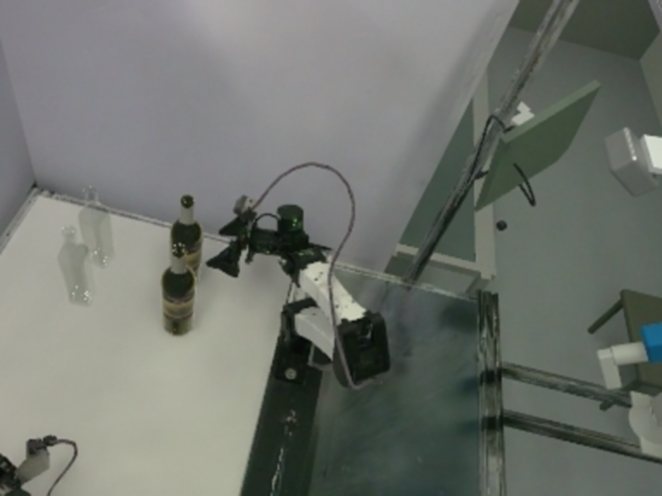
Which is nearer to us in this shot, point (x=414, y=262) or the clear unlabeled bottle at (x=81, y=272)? clear unlabeled bottle at (x=81, y=272)
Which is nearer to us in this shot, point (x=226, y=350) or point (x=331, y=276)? point (x=331, y=276)
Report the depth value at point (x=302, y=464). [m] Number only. 1.2
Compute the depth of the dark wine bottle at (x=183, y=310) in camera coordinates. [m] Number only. 1.3
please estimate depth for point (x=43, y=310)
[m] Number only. 1.3
